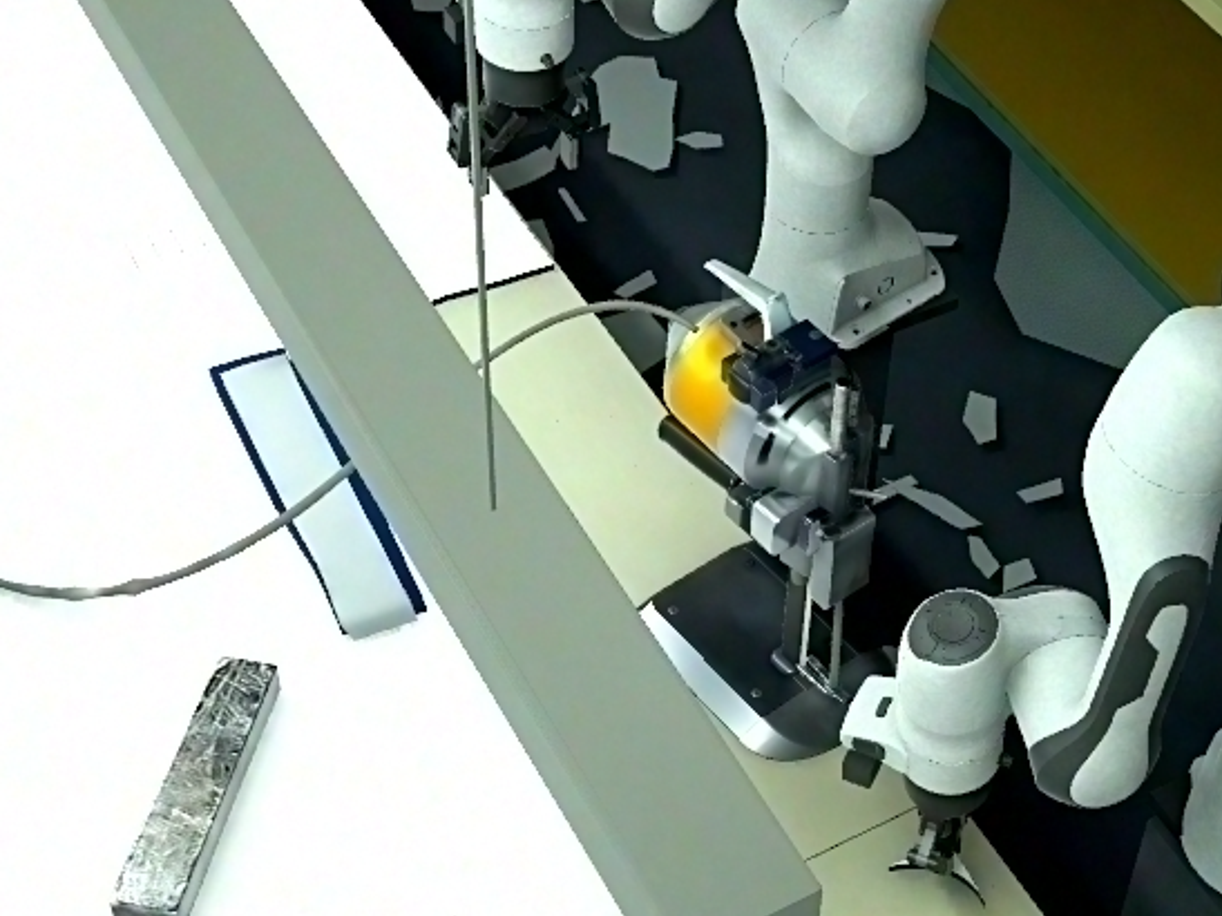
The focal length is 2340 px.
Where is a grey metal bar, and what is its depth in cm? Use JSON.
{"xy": [175, 843], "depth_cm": 199.1}
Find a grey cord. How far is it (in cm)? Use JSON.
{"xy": [65, 593], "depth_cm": 217.6}
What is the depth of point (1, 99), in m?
2.720
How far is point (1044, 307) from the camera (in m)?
3.836
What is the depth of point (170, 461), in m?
2.343
